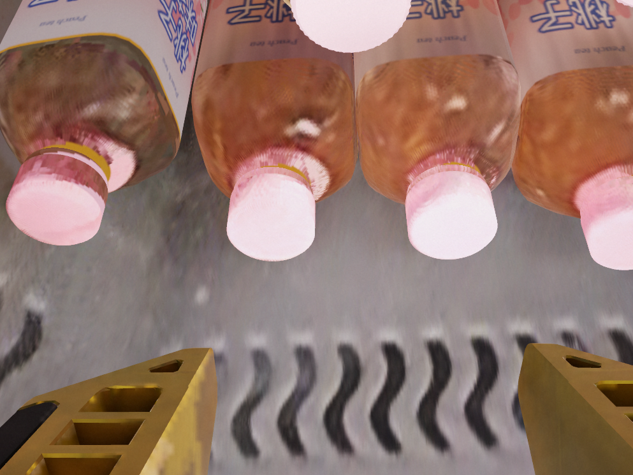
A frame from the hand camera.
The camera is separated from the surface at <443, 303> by 14.6 in.
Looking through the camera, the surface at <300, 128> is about 12.4 in away.
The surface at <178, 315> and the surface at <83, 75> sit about 5.4 in from each other.
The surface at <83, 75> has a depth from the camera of 12.0 in.
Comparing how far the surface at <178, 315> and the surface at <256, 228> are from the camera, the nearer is the surface at <256, 228>.
